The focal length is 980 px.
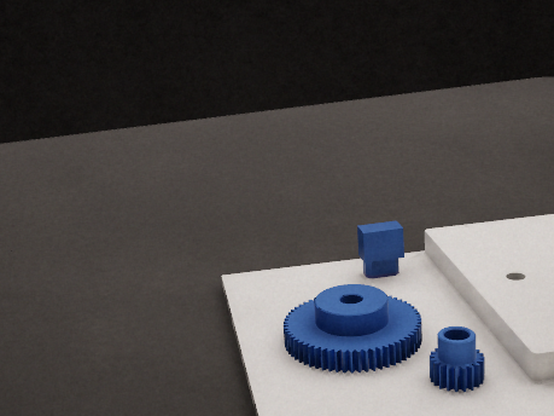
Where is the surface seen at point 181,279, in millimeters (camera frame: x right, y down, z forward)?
(-53, 40, 542)

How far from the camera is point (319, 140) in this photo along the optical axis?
798mm

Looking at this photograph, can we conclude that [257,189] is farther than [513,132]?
No

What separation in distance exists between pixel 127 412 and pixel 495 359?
15.8 centimetres

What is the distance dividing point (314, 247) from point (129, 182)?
0.20 metres

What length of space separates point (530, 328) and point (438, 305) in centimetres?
6.6

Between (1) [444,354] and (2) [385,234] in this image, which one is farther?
(2) [385,234]

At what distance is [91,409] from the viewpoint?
41.5 cm

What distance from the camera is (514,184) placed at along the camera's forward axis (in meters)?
0.66

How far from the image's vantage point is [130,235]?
0.62 metres

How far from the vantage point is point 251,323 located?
0.47 m

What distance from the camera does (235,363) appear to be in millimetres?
445

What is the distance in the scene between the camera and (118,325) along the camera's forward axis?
491 mm

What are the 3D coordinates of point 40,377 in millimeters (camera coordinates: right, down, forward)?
(-107, 77, 445)

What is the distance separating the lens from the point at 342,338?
0.43 metres

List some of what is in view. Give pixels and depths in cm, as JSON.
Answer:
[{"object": "large blue gear", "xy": [363, 334], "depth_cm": 42.7}]

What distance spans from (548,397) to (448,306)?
0.303ft
